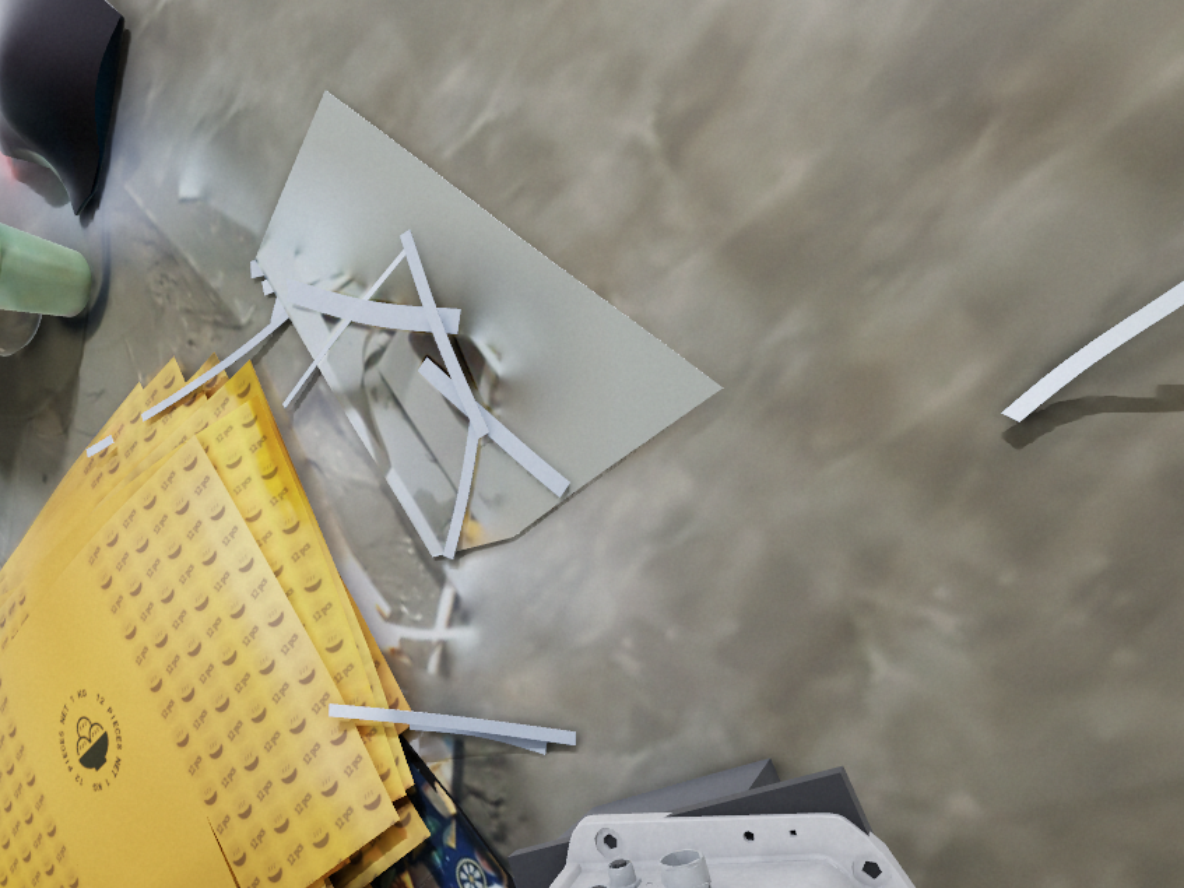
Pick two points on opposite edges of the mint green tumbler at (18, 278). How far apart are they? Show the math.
Actual span: about 8.2 cm
Edge pixels: (15, 310), (23, 230)
Span in pixels = sqrt((23 - 15)^2 + (310 - 230)^2) = 80 px
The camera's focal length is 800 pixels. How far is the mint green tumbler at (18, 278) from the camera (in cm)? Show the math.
Depth = focal length * actual span / span in pixels = 800 * 8.2 / 80 = 82.0 cm
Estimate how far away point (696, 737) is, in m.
0.562
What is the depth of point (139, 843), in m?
0.761
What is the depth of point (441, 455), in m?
0.654
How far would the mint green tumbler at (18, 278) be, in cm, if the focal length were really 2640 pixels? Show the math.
Depth = focal length * actual span / span in pixels = 2640 * 8.2 / 80 = 270.6 cm
